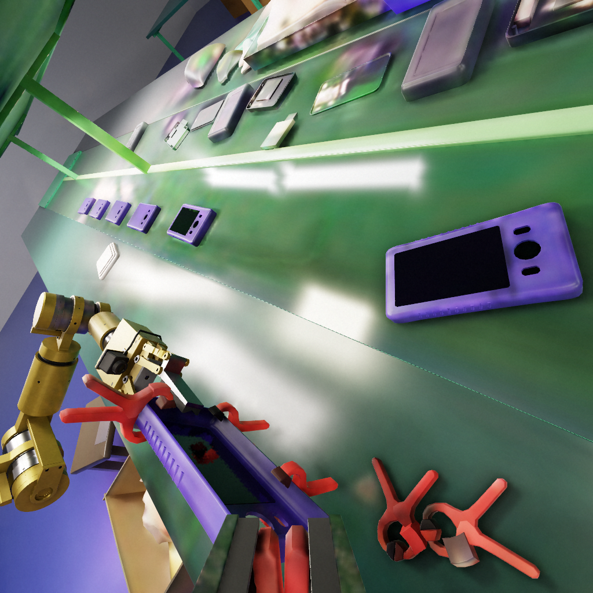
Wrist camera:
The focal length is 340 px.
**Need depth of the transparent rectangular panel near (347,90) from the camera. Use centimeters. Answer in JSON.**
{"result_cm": 76.0}

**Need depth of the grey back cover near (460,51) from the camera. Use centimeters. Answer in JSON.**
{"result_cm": 54.6}

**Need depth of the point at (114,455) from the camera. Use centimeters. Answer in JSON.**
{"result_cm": 133.3}

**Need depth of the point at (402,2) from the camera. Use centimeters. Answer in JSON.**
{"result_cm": 71.6}

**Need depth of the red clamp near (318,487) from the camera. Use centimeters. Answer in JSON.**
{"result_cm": 33.0}

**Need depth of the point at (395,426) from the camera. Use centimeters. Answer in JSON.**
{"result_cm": 39.3}

